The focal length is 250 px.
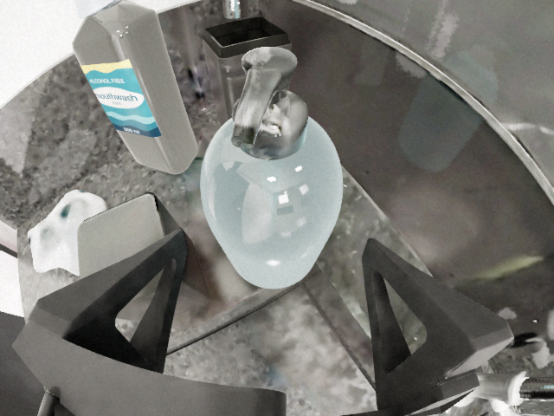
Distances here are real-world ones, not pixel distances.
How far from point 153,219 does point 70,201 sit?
0.200 metres

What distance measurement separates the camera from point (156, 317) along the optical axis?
9.1 cm

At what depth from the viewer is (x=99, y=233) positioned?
0.132 meters

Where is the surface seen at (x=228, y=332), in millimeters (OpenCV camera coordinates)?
(-61, 156, 279)

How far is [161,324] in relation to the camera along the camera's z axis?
0.089m

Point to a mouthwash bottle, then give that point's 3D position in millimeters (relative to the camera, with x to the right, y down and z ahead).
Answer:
(123,35), at (-103, -115, 115)

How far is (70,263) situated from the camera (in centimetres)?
19.8

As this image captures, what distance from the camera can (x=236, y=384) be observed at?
247mm

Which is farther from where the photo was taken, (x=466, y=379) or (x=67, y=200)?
(x=67, y=200)

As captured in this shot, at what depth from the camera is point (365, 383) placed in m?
0.246

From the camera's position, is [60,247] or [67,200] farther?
[67,200]

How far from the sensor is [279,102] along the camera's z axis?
79 mm

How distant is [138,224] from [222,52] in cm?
14.3

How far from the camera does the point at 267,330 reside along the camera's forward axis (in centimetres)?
28.1

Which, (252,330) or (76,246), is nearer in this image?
(76,246)

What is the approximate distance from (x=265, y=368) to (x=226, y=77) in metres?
0.316

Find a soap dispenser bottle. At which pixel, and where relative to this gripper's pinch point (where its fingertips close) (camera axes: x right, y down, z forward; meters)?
(249, 223), offset (-0.010, -0.012, -0.019)

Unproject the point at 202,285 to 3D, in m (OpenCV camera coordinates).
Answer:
(-0.059, 0.062, 0.186)

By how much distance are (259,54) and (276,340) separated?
0.297 meters
